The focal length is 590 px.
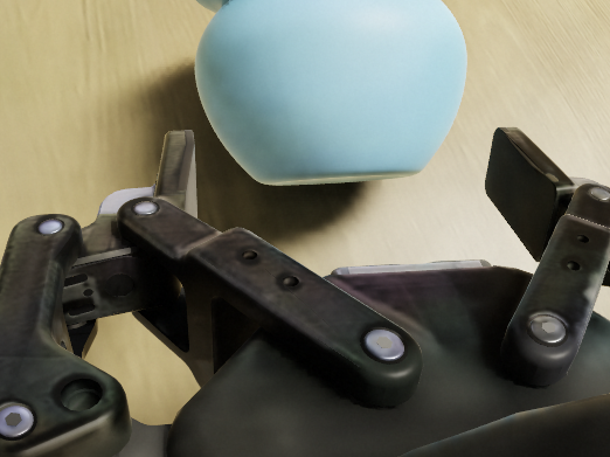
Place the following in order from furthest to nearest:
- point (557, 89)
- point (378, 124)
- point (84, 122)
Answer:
point (557, 89) > point (84, 122) > point (378, 124)

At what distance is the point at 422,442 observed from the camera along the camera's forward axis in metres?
0.073

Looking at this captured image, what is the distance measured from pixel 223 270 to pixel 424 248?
0.170m

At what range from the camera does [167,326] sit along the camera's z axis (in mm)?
118

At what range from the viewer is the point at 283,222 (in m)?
0.246

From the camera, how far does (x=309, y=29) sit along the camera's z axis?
0.165 m

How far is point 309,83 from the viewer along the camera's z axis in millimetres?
169

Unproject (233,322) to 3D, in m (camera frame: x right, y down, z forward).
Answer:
(-0.012, 0.017, 0.103)

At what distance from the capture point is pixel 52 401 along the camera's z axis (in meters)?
0.071

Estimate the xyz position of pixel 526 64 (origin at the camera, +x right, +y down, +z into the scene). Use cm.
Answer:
(11.6, -8.2, 28.6)

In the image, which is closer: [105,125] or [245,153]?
[245,153]

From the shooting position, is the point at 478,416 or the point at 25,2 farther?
the point at 25,2

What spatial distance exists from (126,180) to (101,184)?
0.037 ft

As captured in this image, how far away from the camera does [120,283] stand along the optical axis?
0.113 m

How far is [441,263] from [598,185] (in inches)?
2.00

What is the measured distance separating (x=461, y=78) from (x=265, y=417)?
0.488ft

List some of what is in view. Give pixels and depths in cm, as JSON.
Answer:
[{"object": "small blue pot", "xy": [337, 83], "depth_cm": 16.8}]

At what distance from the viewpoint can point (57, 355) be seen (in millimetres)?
78
